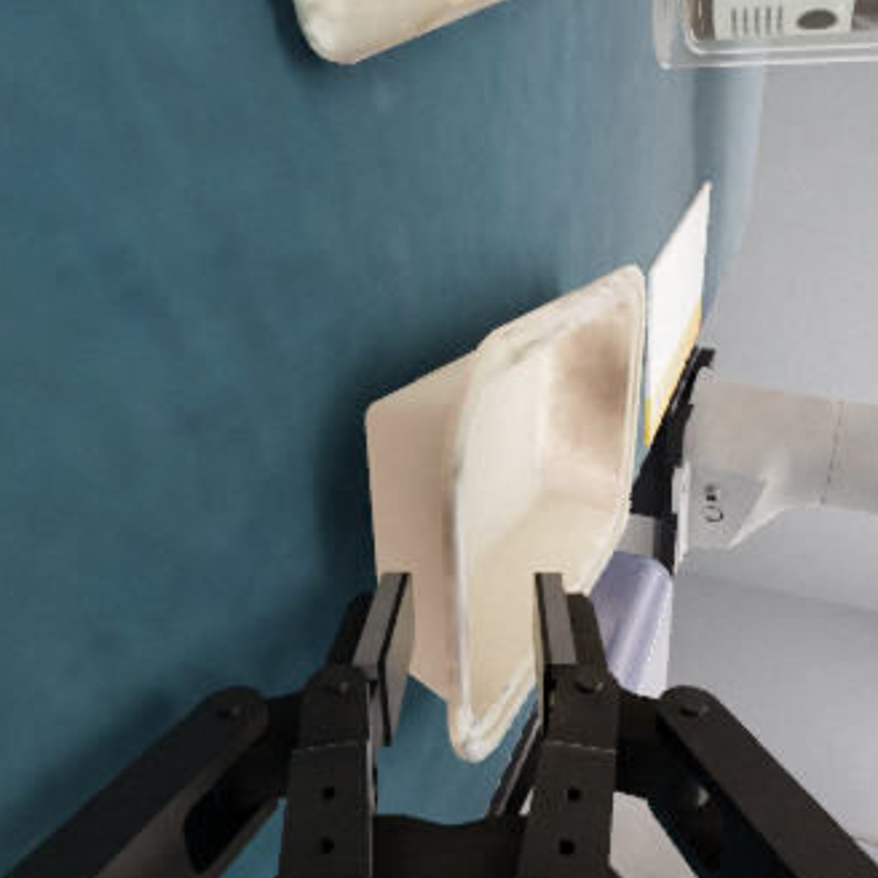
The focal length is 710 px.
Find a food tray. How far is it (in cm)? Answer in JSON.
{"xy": [477, 459], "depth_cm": 26.6}
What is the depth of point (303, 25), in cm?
14.0
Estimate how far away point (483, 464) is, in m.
0.272
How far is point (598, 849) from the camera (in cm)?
9.7
